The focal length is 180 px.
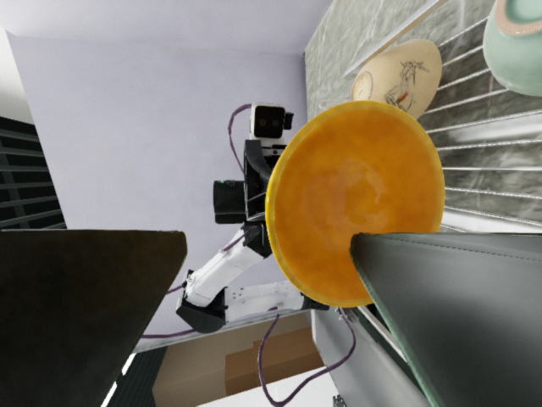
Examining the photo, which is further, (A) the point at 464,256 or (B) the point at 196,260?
(B) the point at 196,260

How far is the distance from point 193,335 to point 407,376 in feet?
2.450

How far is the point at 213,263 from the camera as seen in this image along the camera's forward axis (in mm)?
371

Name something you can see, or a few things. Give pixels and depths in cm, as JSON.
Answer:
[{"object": "silver dish rack", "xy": [427, 8], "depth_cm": 17.2}]

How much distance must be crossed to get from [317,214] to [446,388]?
11.1 centimetres

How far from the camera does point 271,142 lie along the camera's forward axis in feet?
0.843

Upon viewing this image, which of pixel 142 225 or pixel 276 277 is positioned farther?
pixel 276 277

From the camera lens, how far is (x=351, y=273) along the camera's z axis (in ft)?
0.411

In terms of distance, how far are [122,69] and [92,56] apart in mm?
79

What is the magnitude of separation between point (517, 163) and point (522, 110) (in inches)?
2.08

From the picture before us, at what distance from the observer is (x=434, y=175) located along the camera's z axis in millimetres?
109

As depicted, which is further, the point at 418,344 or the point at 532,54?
the point at 532,54

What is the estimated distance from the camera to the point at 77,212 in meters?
0.606

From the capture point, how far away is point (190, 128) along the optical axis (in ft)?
2.093

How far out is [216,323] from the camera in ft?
1.332

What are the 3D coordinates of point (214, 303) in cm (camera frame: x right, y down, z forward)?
(-13.0, 23.0, 42.0)

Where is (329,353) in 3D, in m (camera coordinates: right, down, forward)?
(0.236, 0.609, 0.741)

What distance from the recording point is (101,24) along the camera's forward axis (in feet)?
1.599
